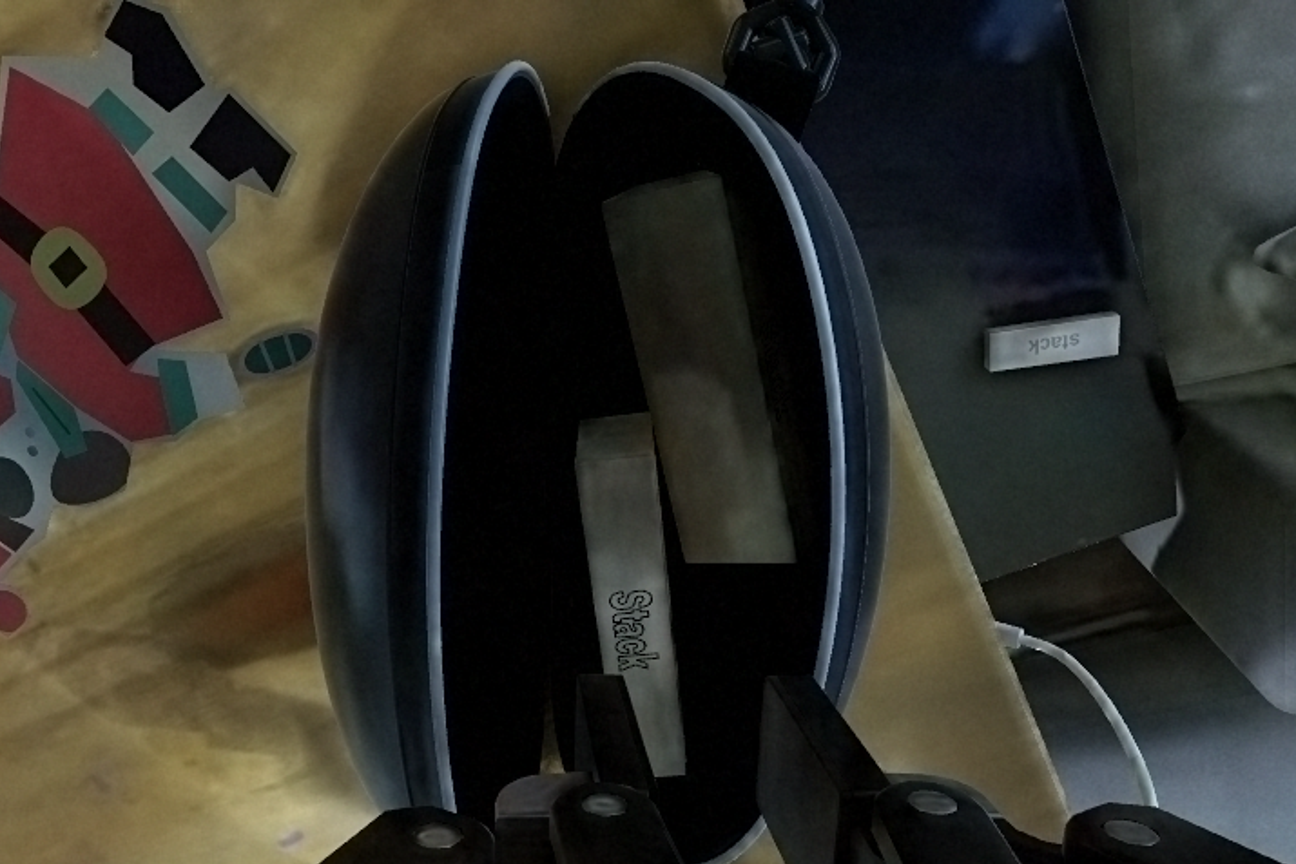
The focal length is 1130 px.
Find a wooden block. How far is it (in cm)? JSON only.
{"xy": [633, 585], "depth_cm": 22.5}
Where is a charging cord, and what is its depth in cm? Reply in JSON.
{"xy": [1010, 636], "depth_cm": 40.1}
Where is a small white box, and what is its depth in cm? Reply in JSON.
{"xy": [1101, 343], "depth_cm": 71.6}
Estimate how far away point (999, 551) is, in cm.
79.7
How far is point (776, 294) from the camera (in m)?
0.21
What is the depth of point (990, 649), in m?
0.25
